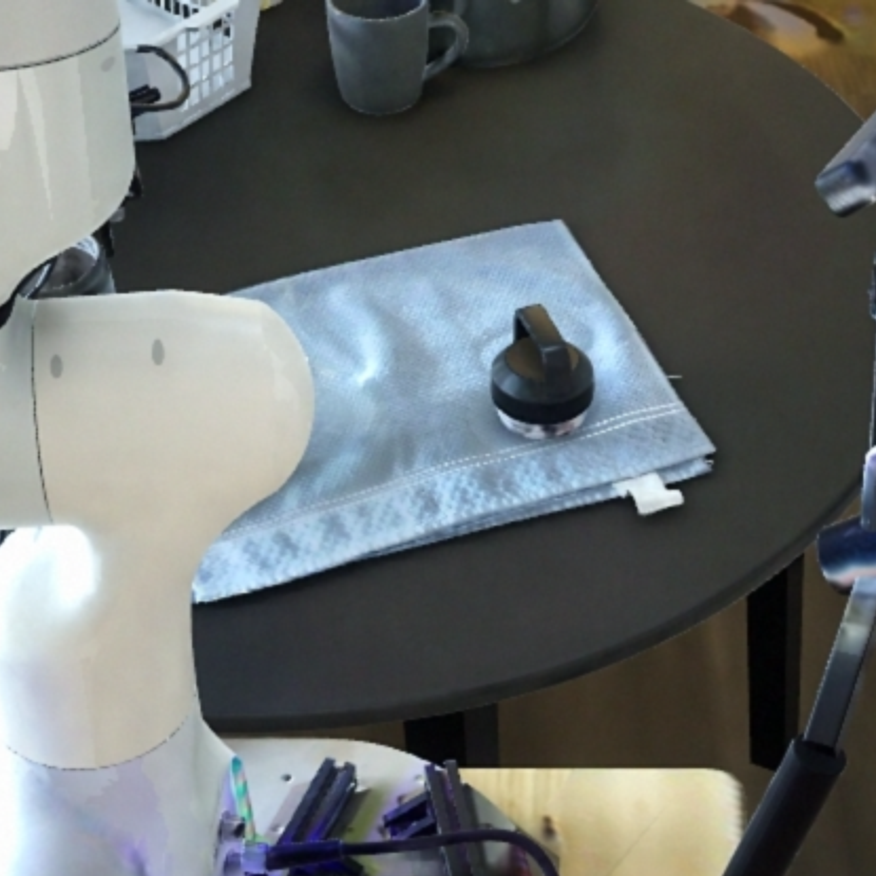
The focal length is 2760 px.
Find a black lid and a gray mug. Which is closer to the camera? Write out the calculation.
Black lid: pixel (535, 391), depth ≈ 203.5 cm
Gray mug: pixel (391, 53), depth ≈ 236.2 cm
Compare the depths: 203.5 < 236.2
Closer: black lid
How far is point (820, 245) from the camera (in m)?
2.27
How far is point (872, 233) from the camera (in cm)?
227.8
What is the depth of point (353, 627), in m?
1.92
